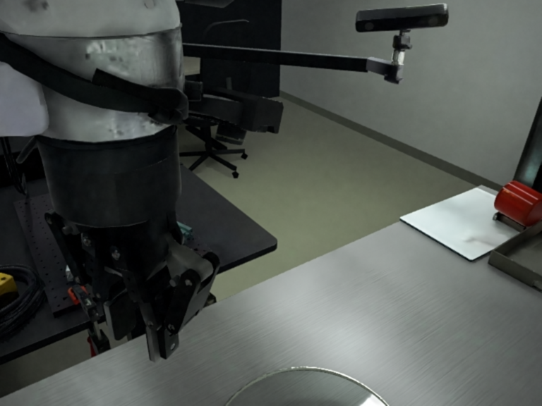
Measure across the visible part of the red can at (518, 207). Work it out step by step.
Real size ≈ 7.8 cm
Endpoints: (512, 219), (529, 187)
Size in the image = √((529 - 512)² + (219 - 187)²) = 36 px
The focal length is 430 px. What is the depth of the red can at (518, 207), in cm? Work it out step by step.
Distance from the camera = focal length × real size / size in the image = 430 × 7.8 / 36 = 93.2 cm
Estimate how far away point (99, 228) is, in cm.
26.6
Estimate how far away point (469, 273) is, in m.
0.852
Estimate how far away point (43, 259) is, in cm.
84.5
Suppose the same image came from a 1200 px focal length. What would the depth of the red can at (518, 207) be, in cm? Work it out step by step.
Distance from the camera = focal length × real size / size in the image = 1200 × 7.8 / 36 = 260.0 cm
